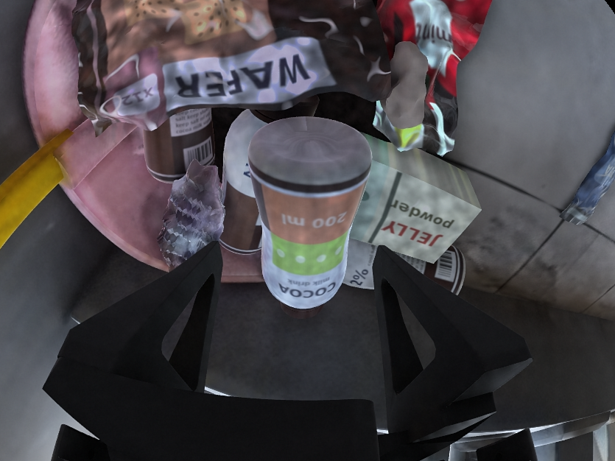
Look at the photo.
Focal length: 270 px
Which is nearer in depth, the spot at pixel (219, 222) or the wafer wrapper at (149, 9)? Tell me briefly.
The wafer wrapper at (149, 9), it seems.
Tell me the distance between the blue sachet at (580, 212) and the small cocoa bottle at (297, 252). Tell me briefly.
Estimated: 252 millimeters.
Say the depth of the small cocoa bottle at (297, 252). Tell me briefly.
Around 129 millimeters.
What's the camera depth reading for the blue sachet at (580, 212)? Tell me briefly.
156 millimeters, roughly.
